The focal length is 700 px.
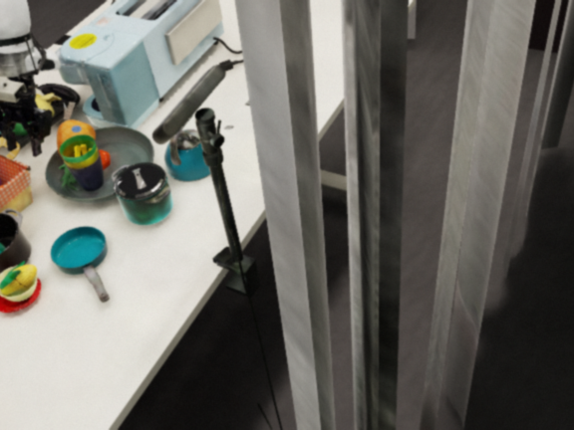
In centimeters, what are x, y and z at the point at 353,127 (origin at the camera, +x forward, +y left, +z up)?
(76.2, -7.3, 9.5)

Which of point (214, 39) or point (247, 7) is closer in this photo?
point (247, 7)

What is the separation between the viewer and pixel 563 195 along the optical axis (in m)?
2.468

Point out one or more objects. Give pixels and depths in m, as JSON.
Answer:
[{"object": "dark lid", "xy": [140, 176], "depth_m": 1.447}, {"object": "teal pot", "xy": [136, 211], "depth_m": 1.452}, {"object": "teal pan", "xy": [83, 257], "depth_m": 1.443}, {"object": "light blue toy appliance", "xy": [149, 67], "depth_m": 1.691}]

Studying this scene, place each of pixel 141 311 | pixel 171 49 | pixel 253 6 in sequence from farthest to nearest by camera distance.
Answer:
pixel 171 49, pixel 141 311, pixel 253 6

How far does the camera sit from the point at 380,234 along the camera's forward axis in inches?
31.25

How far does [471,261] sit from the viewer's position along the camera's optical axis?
1457 millimetres

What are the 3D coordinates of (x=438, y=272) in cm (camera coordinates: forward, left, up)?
(116.3, -25.4, -9.6)

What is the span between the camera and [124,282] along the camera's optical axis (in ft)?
4.555

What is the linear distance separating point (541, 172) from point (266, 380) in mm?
1284

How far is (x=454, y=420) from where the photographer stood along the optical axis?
1925 mm

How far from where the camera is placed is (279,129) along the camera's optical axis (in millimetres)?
363

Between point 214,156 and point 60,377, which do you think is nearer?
point 214,156

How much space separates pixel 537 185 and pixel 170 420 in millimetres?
1509

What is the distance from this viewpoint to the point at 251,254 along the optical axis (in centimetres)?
242.6

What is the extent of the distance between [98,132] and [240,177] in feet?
1.276

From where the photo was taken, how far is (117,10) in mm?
1744

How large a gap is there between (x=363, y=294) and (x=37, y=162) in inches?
44.88
